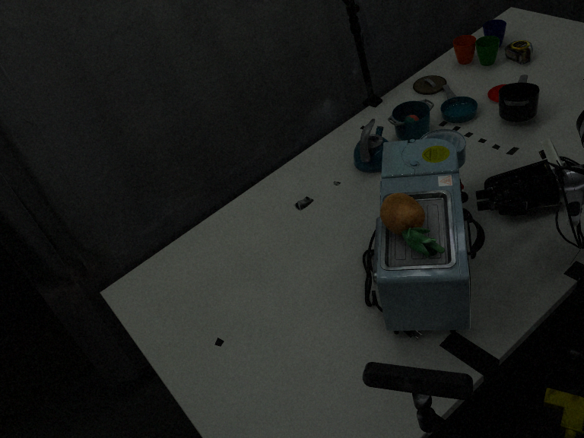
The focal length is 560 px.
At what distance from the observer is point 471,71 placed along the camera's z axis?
1.925 meters

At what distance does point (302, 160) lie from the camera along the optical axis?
1.797 metres

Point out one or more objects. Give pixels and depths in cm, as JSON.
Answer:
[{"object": "plush pineapple", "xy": [398, 205], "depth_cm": 115.4}, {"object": "light blue appliance", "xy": [422, 160], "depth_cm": 134.1}, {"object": "black pot", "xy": [518, 105], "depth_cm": 159.1}, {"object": "blue kettle", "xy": [369, 158], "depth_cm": 163.8}, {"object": "tape measure", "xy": [515, 49], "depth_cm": 187.5}, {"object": "orange cup", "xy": [468, 48], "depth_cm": 190.3}]

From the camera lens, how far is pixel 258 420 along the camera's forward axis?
119.2 cm

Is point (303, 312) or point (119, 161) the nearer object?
point (303, 312)

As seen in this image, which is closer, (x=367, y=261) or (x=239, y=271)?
(x=367, y=261)

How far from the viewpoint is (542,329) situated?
6.616 ft

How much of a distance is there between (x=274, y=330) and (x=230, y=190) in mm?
841

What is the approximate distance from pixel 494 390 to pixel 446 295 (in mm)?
969

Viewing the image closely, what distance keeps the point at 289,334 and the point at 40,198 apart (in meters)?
0.878

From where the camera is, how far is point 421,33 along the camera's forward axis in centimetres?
236.2

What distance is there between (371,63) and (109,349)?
149.8 centimetres

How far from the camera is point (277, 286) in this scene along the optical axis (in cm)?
144.5

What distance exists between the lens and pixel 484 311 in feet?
4.096

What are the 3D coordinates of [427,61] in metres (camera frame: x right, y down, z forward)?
(0.601, -0.695, 2.474)

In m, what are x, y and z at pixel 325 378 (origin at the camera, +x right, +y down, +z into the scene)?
(0.074, 0.349, 1.225)

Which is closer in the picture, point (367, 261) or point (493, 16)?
point (367, 261)

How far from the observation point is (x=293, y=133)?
2150 millimetres
